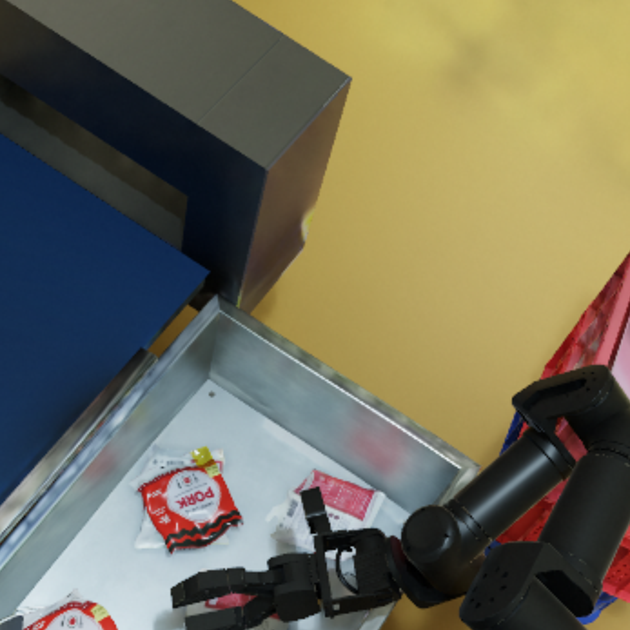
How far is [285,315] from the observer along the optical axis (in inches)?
108.47

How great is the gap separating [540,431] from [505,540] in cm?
93.7

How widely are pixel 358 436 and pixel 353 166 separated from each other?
1.27m

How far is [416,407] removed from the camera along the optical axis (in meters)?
2.69

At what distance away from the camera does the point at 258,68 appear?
5.391 ft

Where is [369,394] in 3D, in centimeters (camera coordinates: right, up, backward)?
(8.6, -12.6, -181.3)

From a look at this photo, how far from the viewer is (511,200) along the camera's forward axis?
3.06 meters

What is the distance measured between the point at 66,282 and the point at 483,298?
1.36 meters

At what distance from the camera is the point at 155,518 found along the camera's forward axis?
6.059ft

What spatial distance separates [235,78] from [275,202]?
17.7cm

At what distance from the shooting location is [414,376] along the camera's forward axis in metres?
2.73

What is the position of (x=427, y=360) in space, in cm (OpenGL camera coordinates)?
(27.1, -10.9, -275.9)

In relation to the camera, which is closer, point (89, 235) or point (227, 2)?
point (227, 2)

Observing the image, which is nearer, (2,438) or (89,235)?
(2,438)

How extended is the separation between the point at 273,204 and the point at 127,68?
26.6 cm

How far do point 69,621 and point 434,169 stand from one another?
74.85 inches

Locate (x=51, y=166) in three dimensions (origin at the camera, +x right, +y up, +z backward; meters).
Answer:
(-0.410, 0.230, -1.870)

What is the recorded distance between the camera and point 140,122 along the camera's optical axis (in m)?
1.65

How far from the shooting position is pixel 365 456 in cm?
191.8

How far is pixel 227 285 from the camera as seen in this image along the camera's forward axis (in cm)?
182.4
